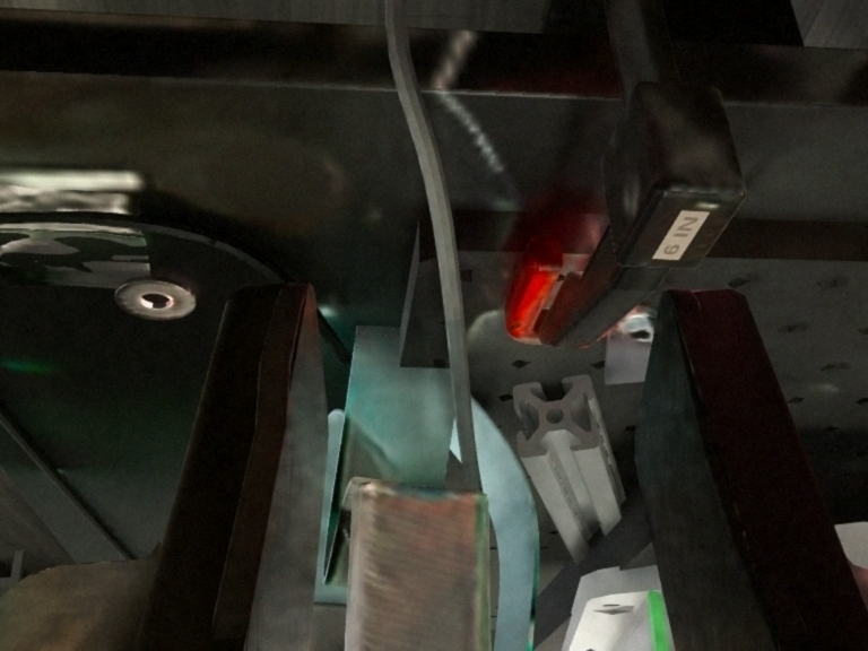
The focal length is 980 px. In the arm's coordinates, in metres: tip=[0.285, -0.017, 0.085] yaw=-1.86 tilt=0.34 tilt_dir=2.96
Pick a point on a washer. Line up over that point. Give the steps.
Washer: pixel (170, 288)
Going straight down, the gripper lands: above the picture
Gap right in the picture ≈ -0.075 m
Gap up in the picture ≈ -0.157 m
Picture right, in the arm's axes = (cos(yaw), sin(yaw)) = (cos(-1.86), sin(-1.86)) = (-0.285, -0.958)
Picture up, in the arm's axes = (-sin(yaw), cos(yaw)) = (0.958, -0.285)
Move = gap right · picture right + gap up · picture up = -0.075 · (-0.285, -0.958) + (-0.157) · (0.958, -0.285) = (-0.129, 0.117) m
New position = tip + move = (0.285, -0.017) + (-0.129, 0.117) = (0.156, 0.100) m
Distance to move = √((-0.129)² + 0.117²) = 0.174 m
Lined up to begin with (within 0.02 m)? 0.174 ≥ 0.02, so no
